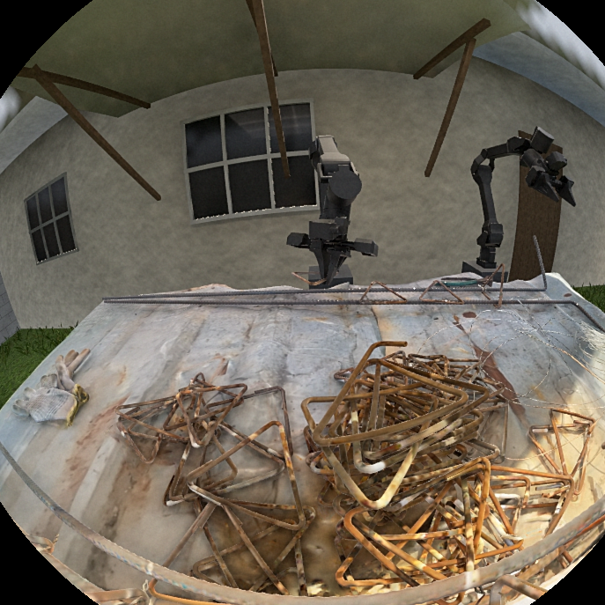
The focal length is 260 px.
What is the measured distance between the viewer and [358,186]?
410 millimetres

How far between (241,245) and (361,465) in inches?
94.31

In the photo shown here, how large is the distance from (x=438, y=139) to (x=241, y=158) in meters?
1.690

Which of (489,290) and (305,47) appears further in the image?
(305,47)

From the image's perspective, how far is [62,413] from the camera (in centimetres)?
27.5

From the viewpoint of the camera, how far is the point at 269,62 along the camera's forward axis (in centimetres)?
97.0

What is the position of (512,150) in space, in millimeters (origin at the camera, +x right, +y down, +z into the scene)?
(634, -468, 498)

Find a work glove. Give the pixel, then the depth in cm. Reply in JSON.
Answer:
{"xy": [70, 363], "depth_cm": 40.1}

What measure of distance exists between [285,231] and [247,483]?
2.243 meters

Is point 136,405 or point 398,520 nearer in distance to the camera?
point 398,520

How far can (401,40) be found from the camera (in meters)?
1.036

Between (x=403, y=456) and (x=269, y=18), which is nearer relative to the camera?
(x=403, y=456)

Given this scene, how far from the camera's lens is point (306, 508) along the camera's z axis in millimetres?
192

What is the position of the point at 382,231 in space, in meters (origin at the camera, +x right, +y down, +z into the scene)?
(0.749, -0.671, 2.271)

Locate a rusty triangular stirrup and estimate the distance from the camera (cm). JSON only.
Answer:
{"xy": [381, 505], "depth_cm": 10.6}

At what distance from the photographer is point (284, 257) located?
240.8 cm

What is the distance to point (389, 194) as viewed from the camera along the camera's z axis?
2.117 meters

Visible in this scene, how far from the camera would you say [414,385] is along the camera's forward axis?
8.38 inches

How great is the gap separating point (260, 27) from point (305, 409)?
156.2cm

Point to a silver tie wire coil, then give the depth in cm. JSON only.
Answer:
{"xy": [599, 339], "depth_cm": 22.6}
